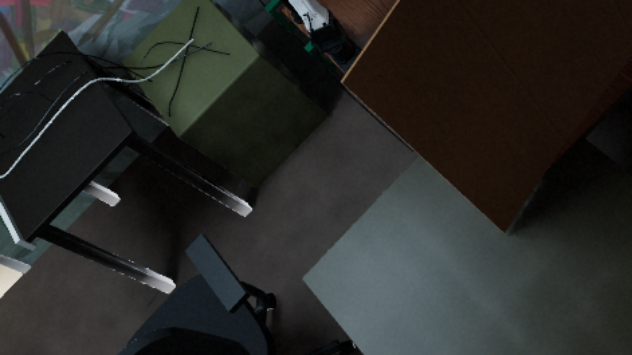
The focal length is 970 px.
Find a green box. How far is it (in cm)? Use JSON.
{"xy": [259, 118], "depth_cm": 343.5}
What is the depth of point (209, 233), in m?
3.68
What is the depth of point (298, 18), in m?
2.84
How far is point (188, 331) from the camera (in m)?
2.34
